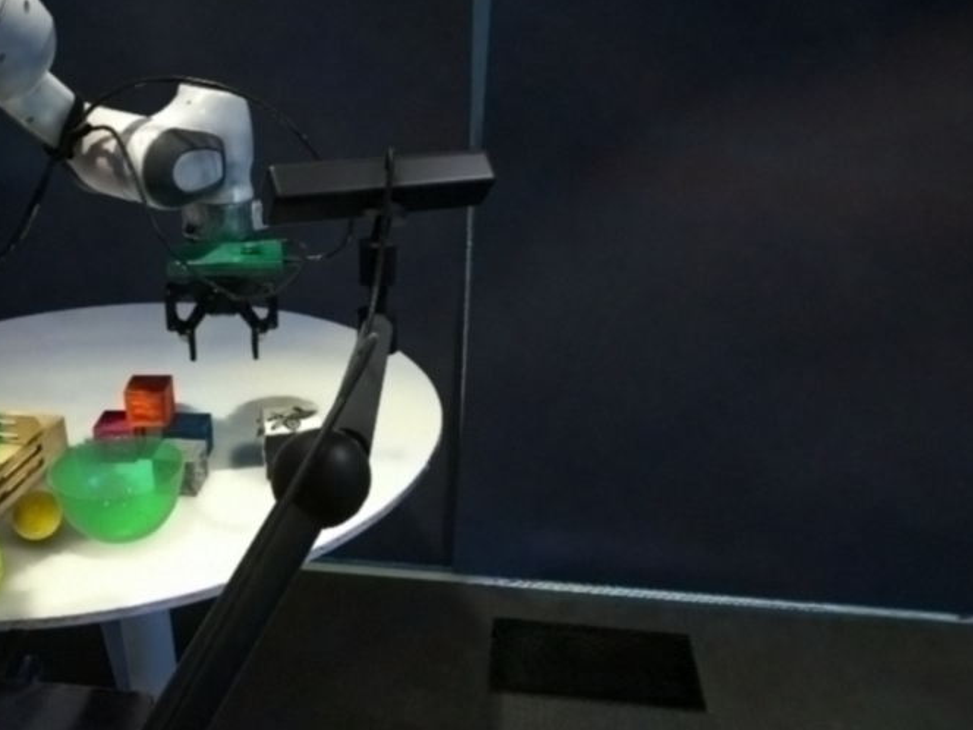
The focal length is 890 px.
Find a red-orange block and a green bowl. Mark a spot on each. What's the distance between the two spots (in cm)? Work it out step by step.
Red-orange block: pixel (147, 403), depth ≈ 118.6 cm
Green bowl: pixel (95, 493), depth ≈ 109.3 cm
Difference in the image plane ≈ 11.1 cm
Depth difference = 118.6 - 109.3 = 9.3 cm
Total distance = √(difference in the image plane² + depth difference²) = √(11.1² + 9.3²) = 14.5 cm
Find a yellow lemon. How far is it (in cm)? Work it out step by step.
Pixel: (38, 516)
Edge pixels: (20, 498), (54, 532)
Apparent size = √((54 - 20)² + (532 - 498)²) = 48 px
Real size ≈ 5.4 cm
Distance from the camera = focal length · real size / apparent size = 890 · 5.4 / 48 = 100.1 cm
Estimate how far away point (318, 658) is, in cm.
193.6
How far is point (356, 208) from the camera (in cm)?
64.3
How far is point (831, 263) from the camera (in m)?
1.80
